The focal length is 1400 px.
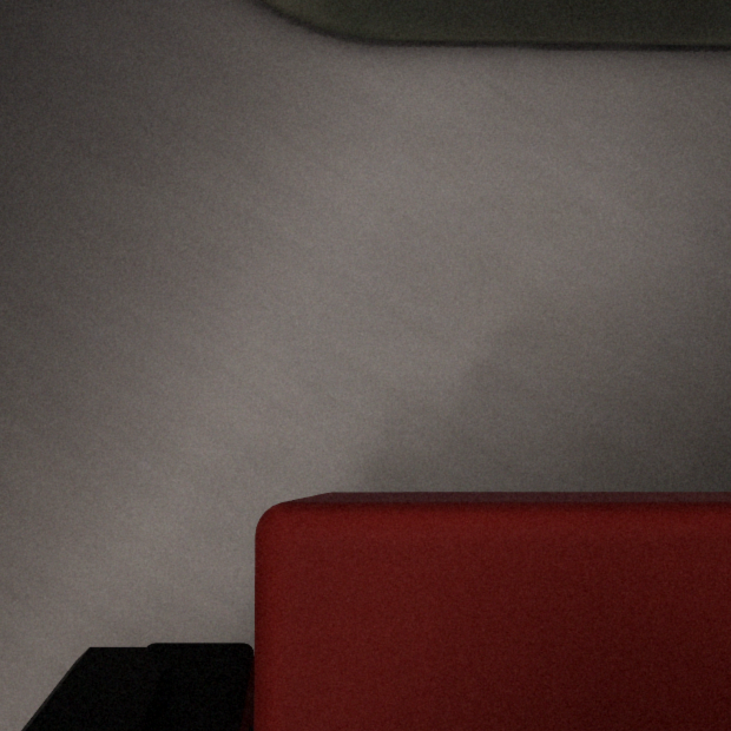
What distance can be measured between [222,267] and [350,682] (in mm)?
123

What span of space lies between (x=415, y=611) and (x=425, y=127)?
12.7cm

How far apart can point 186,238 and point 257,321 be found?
0.048ft

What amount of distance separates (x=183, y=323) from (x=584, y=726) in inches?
4.95

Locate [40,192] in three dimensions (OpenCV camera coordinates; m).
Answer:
(-0.043, -0.023, 0.191)

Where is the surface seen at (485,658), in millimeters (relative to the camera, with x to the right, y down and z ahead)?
(6, 15, 71)

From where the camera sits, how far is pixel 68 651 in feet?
0.609

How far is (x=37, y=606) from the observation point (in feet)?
0.611

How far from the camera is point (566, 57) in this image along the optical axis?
190 mm

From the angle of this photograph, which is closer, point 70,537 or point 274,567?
point 274,567

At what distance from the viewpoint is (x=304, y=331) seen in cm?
18.8

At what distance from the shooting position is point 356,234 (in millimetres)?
189

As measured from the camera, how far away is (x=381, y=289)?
7.41 inches

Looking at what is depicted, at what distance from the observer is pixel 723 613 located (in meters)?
0.070

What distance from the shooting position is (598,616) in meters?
0.071

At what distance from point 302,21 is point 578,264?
0.163 ft

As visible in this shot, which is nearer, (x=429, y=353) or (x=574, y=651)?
(x=574, y=651)

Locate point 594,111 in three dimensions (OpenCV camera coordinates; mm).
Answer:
(31, -34, 189)

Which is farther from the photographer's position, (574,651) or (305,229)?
(305,229)

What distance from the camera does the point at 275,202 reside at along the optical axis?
190 millimetres
